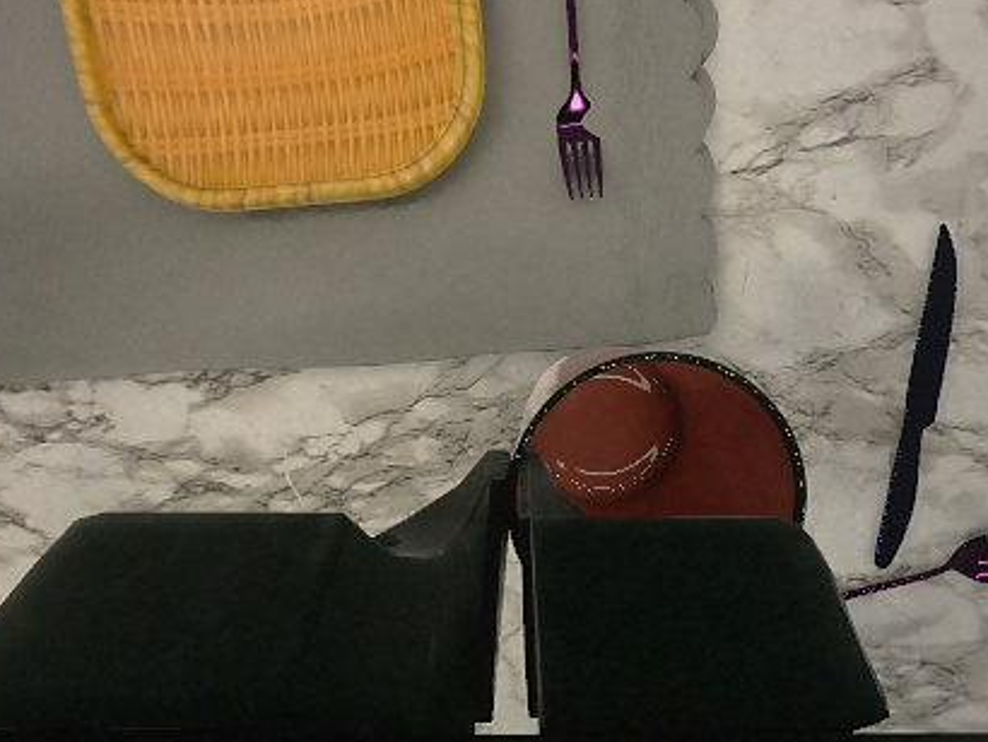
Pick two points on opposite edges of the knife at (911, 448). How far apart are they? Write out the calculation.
Real span ≈ 20.6 cm
Endpoints: (888, 565), (953, 240)
Span in pixels = sqrt((953 - 888)^2 + (565 - 240)^2) = 331 px
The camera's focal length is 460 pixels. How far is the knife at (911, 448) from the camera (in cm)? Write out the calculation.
Distance from the camera = focal length * real span / span in pixels = 460 * 20.6 / 331 = 28.6 cm
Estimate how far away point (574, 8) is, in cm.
23.9
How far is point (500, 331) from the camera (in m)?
0.27
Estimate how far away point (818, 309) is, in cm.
27.6
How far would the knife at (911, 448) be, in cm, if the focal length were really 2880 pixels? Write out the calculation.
Distance from the camera = focal length * real span / span in pixels = 2880 * 20.6 / 331 = 179.2 cm
